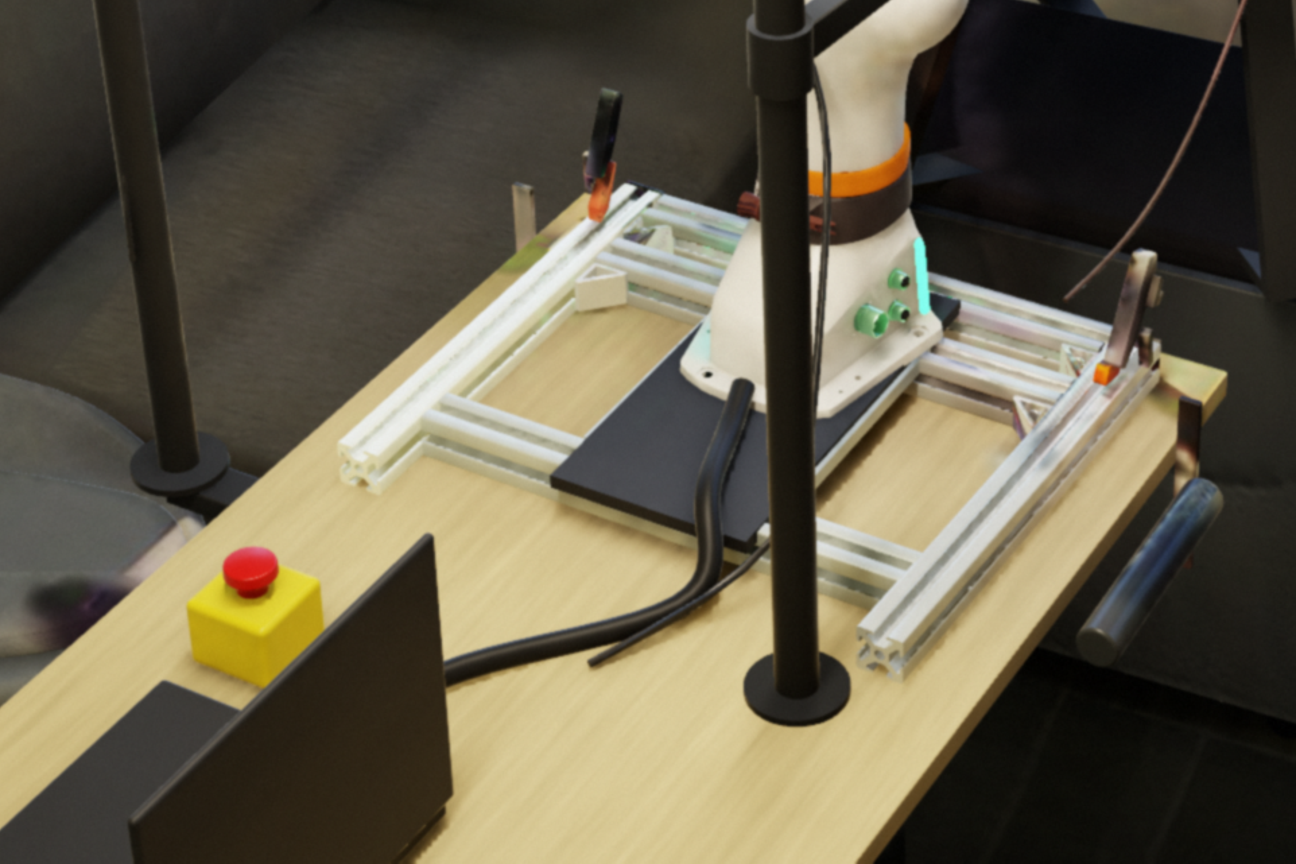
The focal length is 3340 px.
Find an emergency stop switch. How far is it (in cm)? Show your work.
Position in the image: (222, 627)
Endpoints: (210, 668), (295, 570)
Apparent size = sqrt((295 - 210)**2 + (668 - 570)**2) = 130 px
Physical size ~ 9.0 cm
Distance from the camera = focal length * physical size / apparent size = 3340 * 9.0 / 130 = 231.2 cm
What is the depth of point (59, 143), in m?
3.63
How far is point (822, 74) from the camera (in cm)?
251.3
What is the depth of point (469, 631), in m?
2.41
